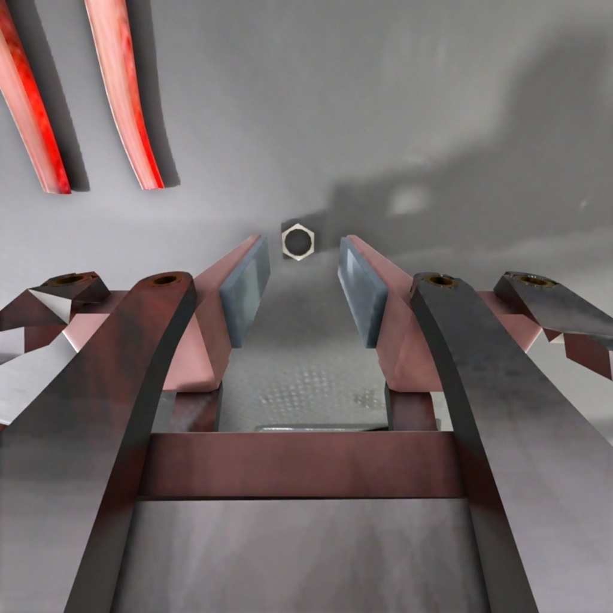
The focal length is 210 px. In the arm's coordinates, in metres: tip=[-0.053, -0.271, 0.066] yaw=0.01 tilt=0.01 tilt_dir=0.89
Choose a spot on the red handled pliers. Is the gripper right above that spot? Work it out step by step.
Red handled pliers: pixel (105, 24)
Going straight down, the gripper lands at: (304, 247)
Offset right in the image ≈ -0.068 m
Offset up in the image ≈ 0.079 m
Image right, in the arm's axes = (cos(yaw), sin(yaw)) = (cos(0.01), sin(0.01)) = (1.000, 0.010)
Image up, in the arm's axes = (-sin(yaw), cos(yaw)) = (-0.010, 1.000)
Move = offset right × image right + offset up × image up = -0.068 × (1.000, 0.010) + 0.079 × (-0.010, 1.000) = (-0.069, 0.078) m
Goal = tip + move = (-0.053, -0.271) + (-0.069, 0.078) = (-0.122, -0.193) m
Distance to move = √((-0.069)² + 0.078²) = 0.104 m
Lined up (within 0.02 m)? 0.104 ≥ 0.02, so no
